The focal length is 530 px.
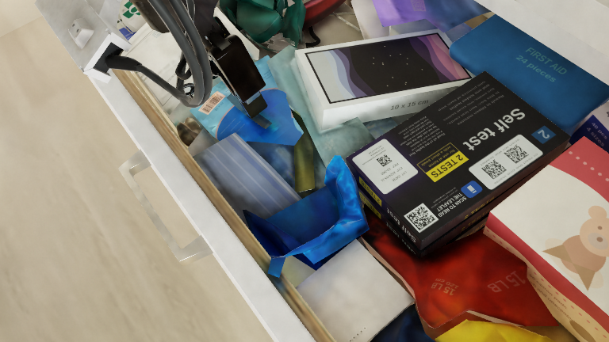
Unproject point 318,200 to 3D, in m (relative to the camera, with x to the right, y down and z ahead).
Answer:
(0.013, 0.029, 0.509)

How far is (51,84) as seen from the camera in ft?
5.76

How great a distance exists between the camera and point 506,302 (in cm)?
43.1

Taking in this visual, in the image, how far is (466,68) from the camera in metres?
0.56

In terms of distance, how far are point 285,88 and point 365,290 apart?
0.23 m

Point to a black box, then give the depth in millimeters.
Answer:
(446,170), 474 millimeters

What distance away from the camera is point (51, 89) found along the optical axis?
174.4cm

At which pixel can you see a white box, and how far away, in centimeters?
(354,77), 54.5 centimeters

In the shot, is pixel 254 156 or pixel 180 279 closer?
pixel 254 156

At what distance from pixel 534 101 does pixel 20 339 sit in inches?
50.19

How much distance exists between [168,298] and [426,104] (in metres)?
0.95

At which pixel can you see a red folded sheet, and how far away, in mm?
(442,273), 436 mm

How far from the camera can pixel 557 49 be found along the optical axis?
49.6 centimetres

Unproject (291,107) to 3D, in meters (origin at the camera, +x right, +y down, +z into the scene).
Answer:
(-0.014, -0.068, 0.566)

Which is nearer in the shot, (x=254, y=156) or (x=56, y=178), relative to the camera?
(x=254, y=156)

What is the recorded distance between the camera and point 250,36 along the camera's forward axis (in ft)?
2.11

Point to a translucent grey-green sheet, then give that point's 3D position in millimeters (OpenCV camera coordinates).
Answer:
(293,81), at (-12, -96, 564)

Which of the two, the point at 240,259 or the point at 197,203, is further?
the point at 197,203

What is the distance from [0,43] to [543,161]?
198.9 centimetres

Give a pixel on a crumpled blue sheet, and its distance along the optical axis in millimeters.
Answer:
(338, 203), 482 millimeters

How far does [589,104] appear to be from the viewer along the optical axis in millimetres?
513

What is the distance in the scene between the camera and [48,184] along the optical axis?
1526mm
